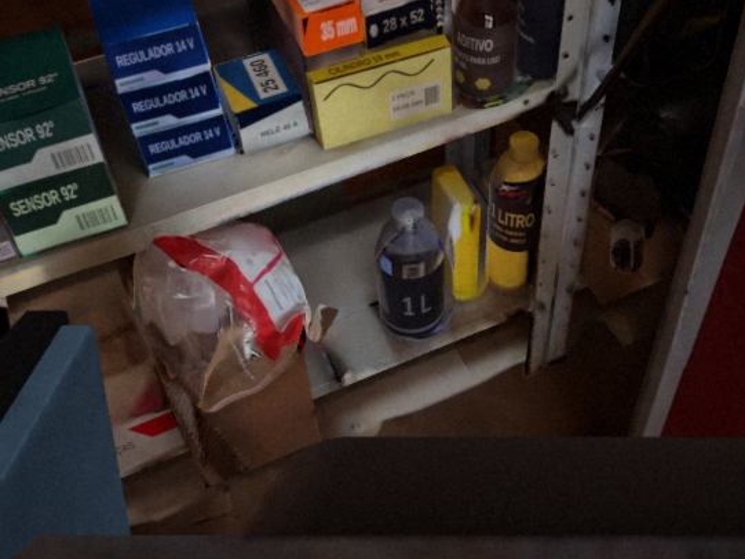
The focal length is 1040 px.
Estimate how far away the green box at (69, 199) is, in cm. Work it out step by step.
Actual size ~ 10.2 cm
Endpoints: (4, 223), (115, 184)
Size in the image = sqrt((115 - 4)**2 + (223 - 184)**2) = 118 px
Depth = focal length * actual size / size in the image = 1040 * 10.2 / 118 = 89.9 cm
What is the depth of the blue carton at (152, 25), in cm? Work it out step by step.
Actual size ~ 8.6 cm
Endpoints: (100, 41), (195, 13)
Size in the image = sqrt((195 - 100)**2 + (41 - 13)**2) = 99 px
Depth = focal length * actual size / size in the image = 1040 * 8.6 / 99 = 90.3 cm
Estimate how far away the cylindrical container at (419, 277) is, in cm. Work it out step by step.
Actual size ~ 8.6 cm
Endpoints: (377, 277), (444, 277)
Size in the image = 444 - 377 = 67 px
Depth = focal length * actual size / size in the image = 1040 * 8.6 / 67 = 133.5 cm
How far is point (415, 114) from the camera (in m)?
1.070
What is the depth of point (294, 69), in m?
1.045
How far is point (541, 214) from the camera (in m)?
1.310
